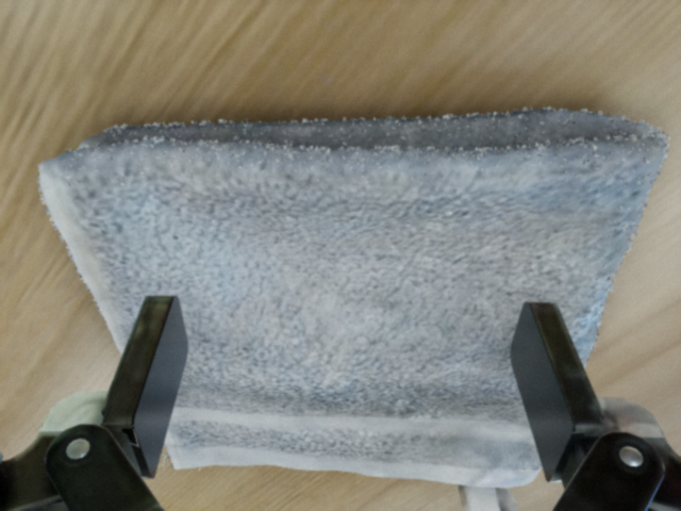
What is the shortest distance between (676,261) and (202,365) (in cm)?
17.5

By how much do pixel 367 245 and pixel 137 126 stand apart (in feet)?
0.262

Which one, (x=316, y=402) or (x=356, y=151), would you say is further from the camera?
(x=316, y=402)

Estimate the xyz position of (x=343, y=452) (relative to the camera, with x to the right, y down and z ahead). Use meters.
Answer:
(0.001, 0.085, 0.250)

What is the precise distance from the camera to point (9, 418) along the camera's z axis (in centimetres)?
27.0

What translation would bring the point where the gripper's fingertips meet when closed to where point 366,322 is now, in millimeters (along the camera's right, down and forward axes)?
(7, 13, 46)

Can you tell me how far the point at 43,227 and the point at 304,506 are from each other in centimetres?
21.0

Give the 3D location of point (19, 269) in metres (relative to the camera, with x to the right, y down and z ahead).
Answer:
(-0.118, 0.005, 0.212)

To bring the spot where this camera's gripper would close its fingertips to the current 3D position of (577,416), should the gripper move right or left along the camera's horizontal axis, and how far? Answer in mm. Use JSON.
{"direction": "right", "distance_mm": 45}

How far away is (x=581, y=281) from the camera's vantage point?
185 millimetres

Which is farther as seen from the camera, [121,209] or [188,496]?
[188,496]

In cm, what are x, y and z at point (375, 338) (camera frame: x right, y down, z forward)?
(1.2, 2.9, 20.6)

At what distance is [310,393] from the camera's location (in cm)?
22.0

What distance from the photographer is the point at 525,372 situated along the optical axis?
142 mm

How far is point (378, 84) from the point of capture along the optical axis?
16.8 centimetres

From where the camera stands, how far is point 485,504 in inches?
10.34

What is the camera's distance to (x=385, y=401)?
0.229 metres

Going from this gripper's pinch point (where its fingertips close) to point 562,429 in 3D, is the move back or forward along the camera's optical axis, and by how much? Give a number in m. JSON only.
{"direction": "back", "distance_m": 0.039}

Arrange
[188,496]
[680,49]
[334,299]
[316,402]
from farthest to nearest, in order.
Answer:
1. [188,496]
2. [316,402]
3. [334,299]
4. [680,49]

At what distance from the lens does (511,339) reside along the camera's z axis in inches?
8.04

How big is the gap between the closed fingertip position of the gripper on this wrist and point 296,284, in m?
0.043

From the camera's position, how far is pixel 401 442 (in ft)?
0.805

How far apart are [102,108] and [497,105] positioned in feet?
0.387

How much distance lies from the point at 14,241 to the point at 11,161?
1.33 inches

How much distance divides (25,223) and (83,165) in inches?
2.62

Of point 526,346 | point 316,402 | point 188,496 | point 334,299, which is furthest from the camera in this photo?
point 188,496

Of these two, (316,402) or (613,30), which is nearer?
(613,30)
